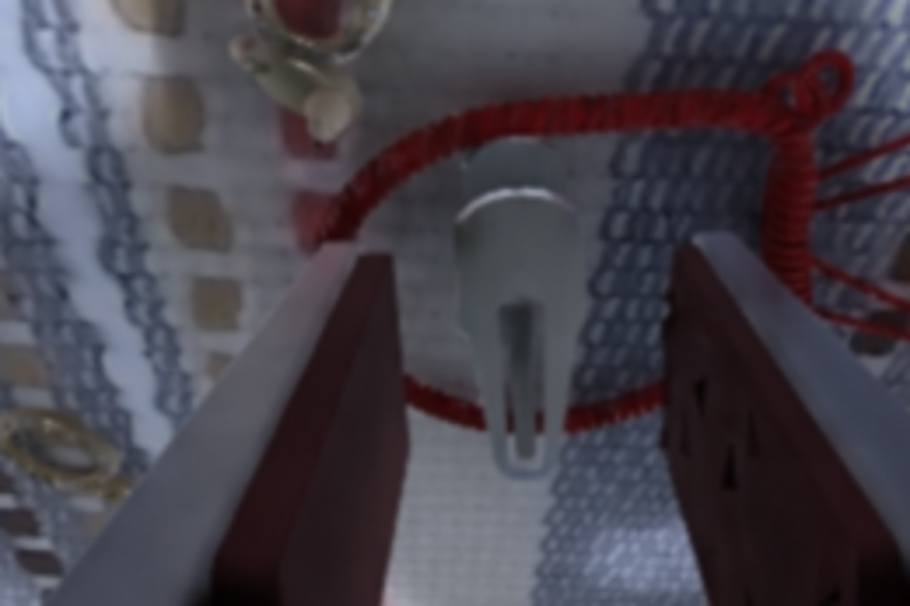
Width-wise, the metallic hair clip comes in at 1.3 centimeters.
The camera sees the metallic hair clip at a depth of 7.4 centimeters.
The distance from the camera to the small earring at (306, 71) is 7.5 centimeters.
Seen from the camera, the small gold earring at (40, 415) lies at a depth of 11.3 centimeters.
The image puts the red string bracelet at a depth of 8.2 centimeters.
